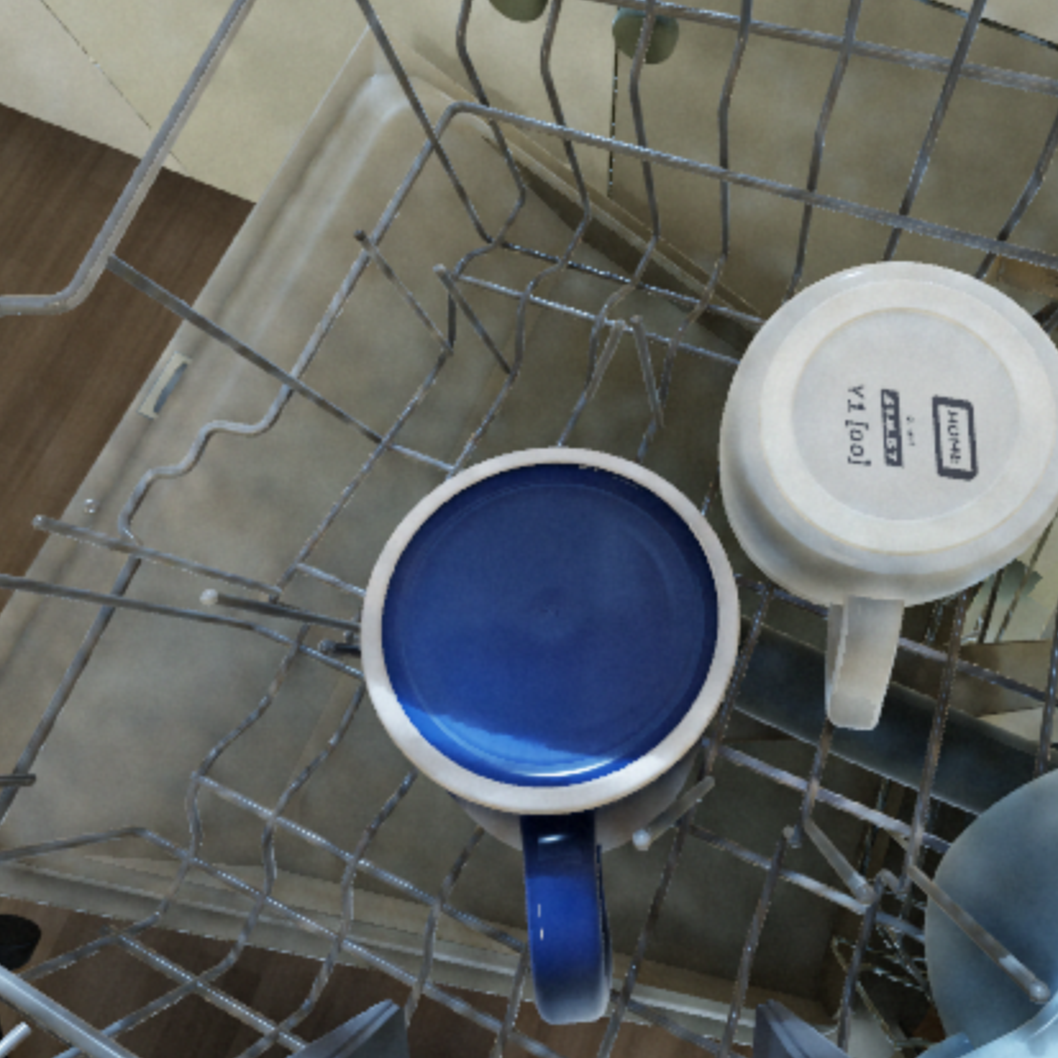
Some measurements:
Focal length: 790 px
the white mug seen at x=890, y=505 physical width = 8 centimeters
